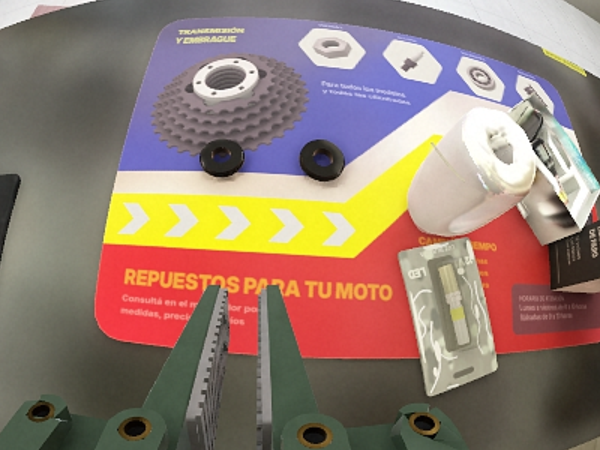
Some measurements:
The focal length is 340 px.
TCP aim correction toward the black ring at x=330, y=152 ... right: 7cm and up: 6cm
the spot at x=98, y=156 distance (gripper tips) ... 28cm
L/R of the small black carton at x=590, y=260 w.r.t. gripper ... right
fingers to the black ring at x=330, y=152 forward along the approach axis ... 20cm
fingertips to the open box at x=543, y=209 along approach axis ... 15cm
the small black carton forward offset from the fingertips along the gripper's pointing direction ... 9cm
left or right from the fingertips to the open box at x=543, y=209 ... right
